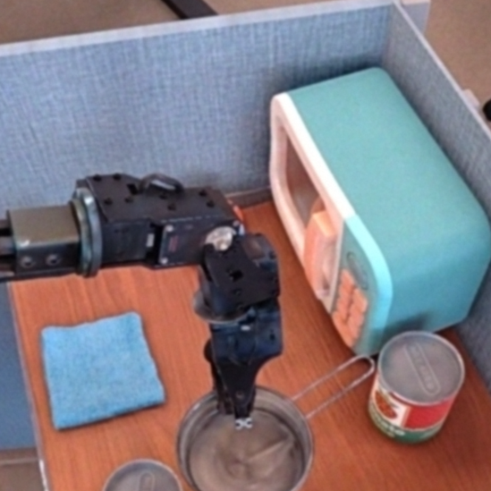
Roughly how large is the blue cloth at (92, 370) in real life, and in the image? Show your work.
Actual size ≈ 10.3 cm
Opposite edges: (45, 379), (152, 359)
Apparent size = sqrt((152 - 45)^2 + (379 - 359)^2) = 109 px
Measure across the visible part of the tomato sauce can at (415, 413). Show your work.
Actual size ≈ 6.2 cm
Opposite edges: (369, 398), (442, 423)
Apparent size = sqrt((442 - 369)^2 + (423 - 398)^2) = 77 px
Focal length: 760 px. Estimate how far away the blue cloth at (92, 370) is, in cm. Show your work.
Depth = focal length * actual size / apparent size = 760 * 10.3 / 109 = 71.8 cm
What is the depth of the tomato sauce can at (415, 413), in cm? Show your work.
Depth = focal length * actual size / apparent size = 760 * 6.2 / 77 = 61.2 cm
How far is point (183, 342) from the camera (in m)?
0.729
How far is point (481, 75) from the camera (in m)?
1.841
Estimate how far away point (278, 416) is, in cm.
56.8
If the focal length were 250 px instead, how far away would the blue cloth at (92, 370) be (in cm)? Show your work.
Depth = focal length * actual size / apparent size = 250 * 10.3 / 109 = 23.6 cm
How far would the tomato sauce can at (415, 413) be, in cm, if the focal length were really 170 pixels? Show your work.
Depth = focal length * actual size / apparent size = 170 * 6.2 / 77 = 13.7 cm
